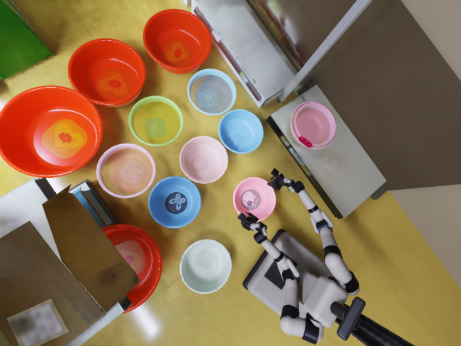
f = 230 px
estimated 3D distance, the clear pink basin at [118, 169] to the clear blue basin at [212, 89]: 0.95 meters
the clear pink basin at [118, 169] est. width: 0.37 meters
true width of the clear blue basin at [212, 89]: 0.37 meters
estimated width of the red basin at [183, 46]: 0.50 meters
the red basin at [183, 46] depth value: 1.87 meters
